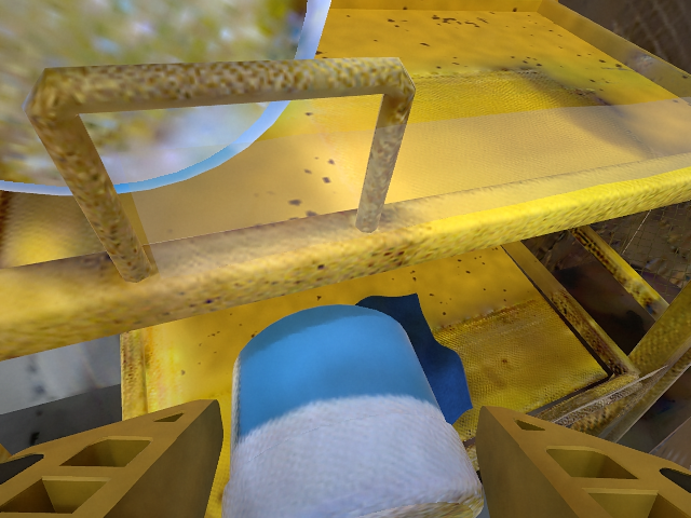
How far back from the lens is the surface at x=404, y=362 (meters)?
0.090 m.
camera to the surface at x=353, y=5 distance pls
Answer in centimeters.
19.5 cm.
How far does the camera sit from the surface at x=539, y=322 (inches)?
10.3 in.
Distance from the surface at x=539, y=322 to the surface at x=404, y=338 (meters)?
0.203 m.
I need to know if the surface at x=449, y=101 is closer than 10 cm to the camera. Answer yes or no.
No.
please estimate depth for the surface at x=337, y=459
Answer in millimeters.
65 mm.
